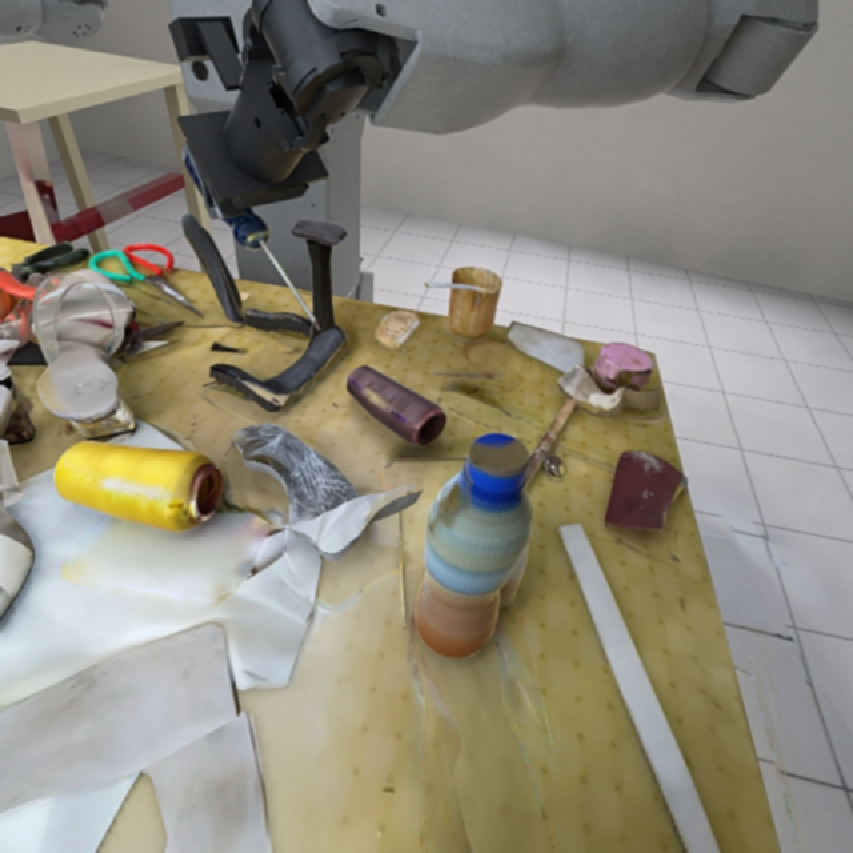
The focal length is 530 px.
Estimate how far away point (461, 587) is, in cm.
33.5
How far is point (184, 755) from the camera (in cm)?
33.6
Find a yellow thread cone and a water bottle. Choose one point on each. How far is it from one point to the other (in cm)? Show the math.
Yellow thread cone: at (157, 495), depth: about 41.7 cm
Water bottle: at (447, 620), depth: about 37.0 cm
Gap across the image: about 23.9 cm
Depth gap = 41.7 - 37.0 = 4.7 cm
Total distance = sqrt(gap across the image^2 + depth gap^2) = sqrt(23.9^2 + 4.7^2) = 24.4 cm
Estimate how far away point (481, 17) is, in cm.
32.8
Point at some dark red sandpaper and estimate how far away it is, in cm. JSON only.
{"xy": [632, 500], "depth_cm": 51.5}
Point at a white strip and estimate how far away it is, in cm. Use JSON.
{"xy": [649, 731], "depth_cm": 37.0}
